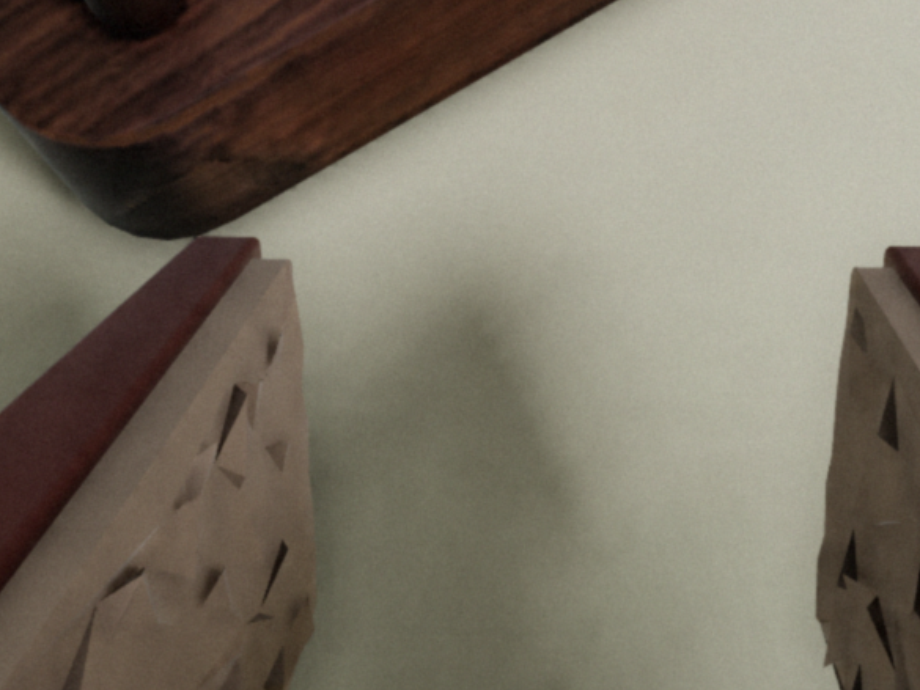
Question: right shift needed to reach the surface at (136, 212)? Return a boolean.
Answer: false

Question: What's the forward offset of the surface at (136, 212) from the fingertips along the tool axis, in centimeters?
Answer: Around 4.1 centimeters to go.

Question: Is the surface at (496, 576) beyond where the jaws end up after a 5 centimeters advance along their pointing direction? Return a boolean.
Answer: false

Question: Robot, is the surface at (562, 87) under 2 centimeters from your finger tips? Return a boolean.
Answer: false

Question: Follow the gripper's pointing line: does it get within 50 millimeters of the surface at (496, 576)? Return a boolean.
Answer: true

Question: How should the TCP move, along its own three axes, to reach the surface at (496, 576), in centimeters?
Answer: The gripper should go 0.6 centimeters left, 2.6 centimeters down and 2.6 centimeters forward.

